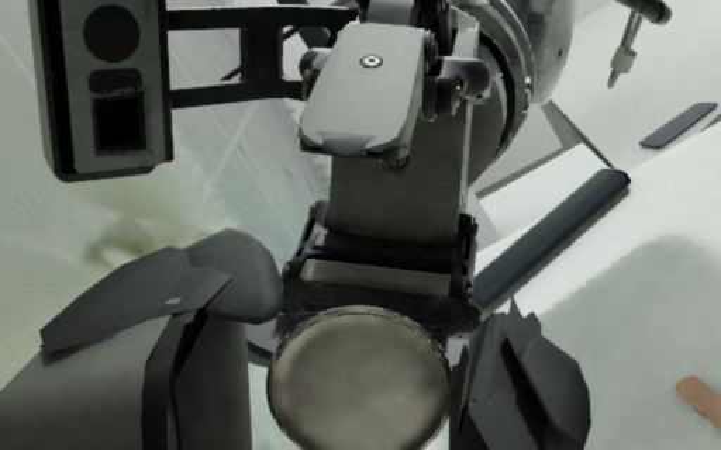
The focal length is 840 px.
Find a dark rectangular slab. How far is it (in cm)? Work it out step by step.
Location: (690, 116)
Endpoints: (648, 147), (710, 102)
Size in the image = √((710 − 648)² + (147 − 102)²) = 77 px
Actual size ≈ 12.3 cm
Distance = focal length × actual size ÷ size in the image = 840 × 12.3 ÷ 77 = 134.2 cm
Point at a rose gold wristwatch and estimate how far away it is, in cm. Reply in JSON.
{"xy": [687, 390], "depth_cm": 40.6}
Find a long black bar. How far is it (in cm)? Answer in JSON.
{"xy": [593, 189], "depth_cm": 61.4}
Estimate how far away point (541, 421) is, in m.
0.109
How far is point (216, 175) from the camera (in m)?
0.632
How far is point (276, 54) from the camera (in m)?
0.300
